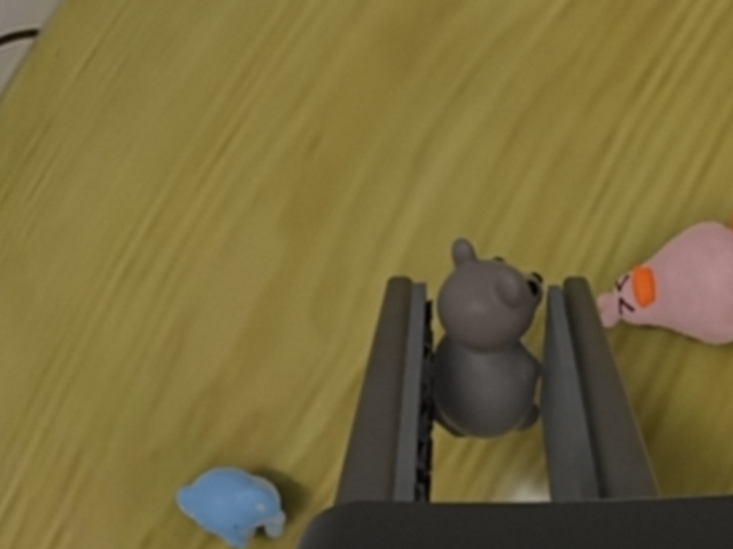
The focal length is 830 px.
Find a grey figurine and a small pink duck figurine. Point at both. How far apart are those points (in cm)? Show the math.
Grey figurine: pixel (485, 408), depth ~ 12.6 cm
Small pink duck figurine: pixel (698, 292), depth ~ 17.2 cm
Offset across the image ~ 4.9 cm
Depth offset = 17.2 - 12.6 = 4.6 cm
Distance = sqrt(offset across the image**2 + depth offset**2) = sqrt(4.9**2 + 4.6**2) = 6.7 cm
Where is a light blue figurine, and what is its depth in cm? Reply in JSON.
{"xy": [216, 504], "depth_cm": 18.1}
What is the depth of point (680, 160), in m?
0.206
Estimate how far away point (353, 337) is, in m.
0.214
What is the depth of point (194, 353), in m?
0.225
